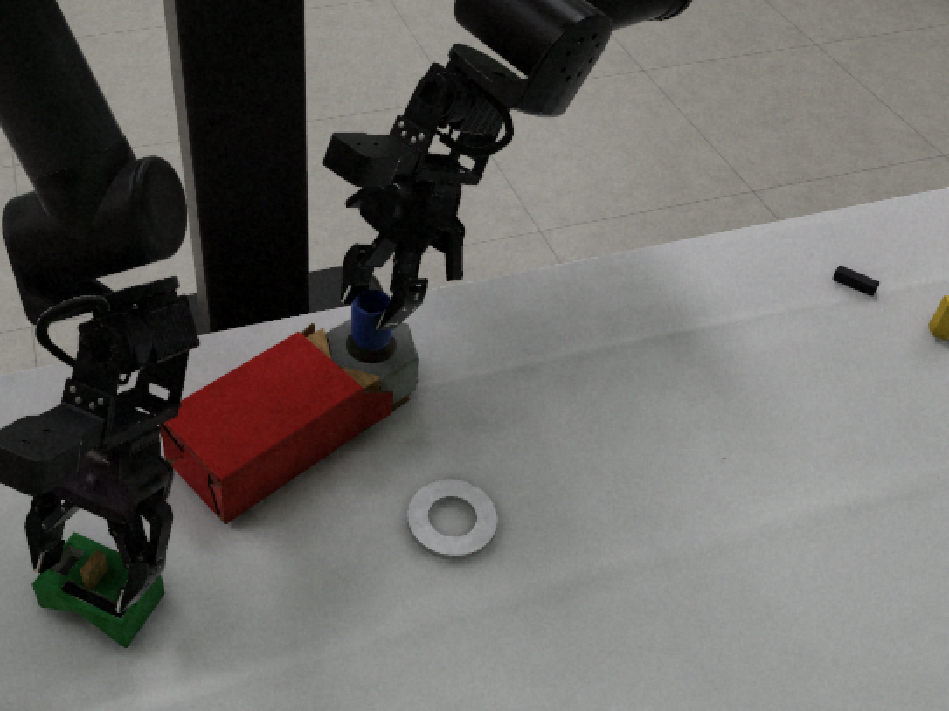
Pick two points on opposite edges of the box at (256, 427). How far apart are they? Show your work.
Real size ≈ 17.8 cm
Edge pixels: (181, 477), (342, 370)
Size in the image = sqrt((342 - 181)^2 + (477 - 370)^2) = 193 px
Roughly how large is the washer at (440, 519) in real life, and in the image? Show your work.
Real size ≈ 8.2 cm
Edge pixels: (407, 519), (497, 519)
Size in the image = 497 - 407 = 90 px
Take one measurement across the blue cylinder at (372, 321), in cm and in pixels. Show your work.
Real size ≈ 5.8 cm
Edge pixels: (372, 290), (372, 350)
Size in the image = 350 - 290 = 60 px
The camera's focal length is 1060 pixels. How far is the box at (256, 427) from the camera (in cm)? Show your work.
Depth = focal length * real size / size in the image = 1060 * 17.8 / 193 = 97.8 cm
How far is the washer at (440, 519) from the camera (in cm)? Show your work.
Depth = focal length * real size / size in the image = 1060 * 8.2 / 90 = 96.6 cm
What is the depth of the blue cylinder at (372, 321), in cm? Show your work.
Depth = focal length * real size / size in the image = 1060 * 5.8 / 60 = 102.5 cm
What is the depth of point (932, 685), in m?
0.871
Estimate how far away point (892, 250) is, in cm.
127.1
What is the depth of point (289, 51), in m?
1.351
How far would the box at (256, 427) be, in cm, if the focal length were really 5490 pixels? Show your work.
Depth = focal length * real size / size in the image = 5490 * 17.8 / 193 = 506.3 cm
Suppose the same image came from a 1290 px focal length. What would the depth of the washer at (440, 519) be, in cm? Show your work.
Depth = focal length * real size / size in the image = 1290 * 8.2 / 90 = 117.5 cm
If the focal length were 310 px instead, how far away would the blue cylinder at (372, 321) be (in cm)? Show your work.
Depth = focal length * real size / size in the image = 310 * 5.8 / 60 = 30.0 cm
